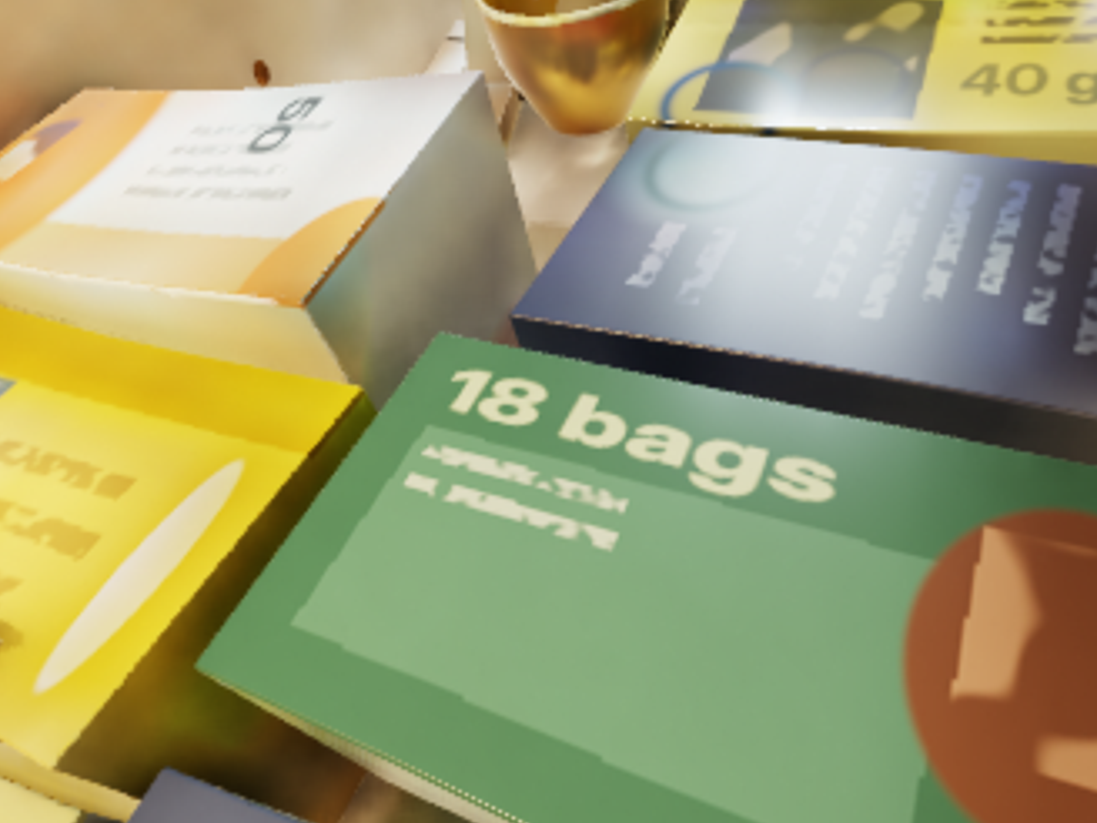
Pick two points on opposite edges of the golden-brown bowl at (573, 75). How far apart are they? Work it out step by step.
Physical size ≈ 6.3 cm
Opposite edges: (488, 33), (665, 33)
Size in pixels = 665 - 488 = 177 px
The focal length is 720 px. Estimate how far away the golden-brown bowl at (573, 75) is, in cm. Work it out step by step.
Distance = focal length × physical size / size in pixels = 720 × 6.3 / 177 = 25.6 cm
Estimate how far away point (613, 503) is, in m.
0.105
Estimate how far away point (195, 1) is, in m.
0.231
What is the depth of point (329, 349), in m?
0.125
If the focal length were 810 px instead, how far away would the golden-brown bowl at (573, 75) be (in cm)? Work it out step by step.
Distance = focal length × physical size / size in pixels = 810 × 6.3 / 177 = 28.8 cm
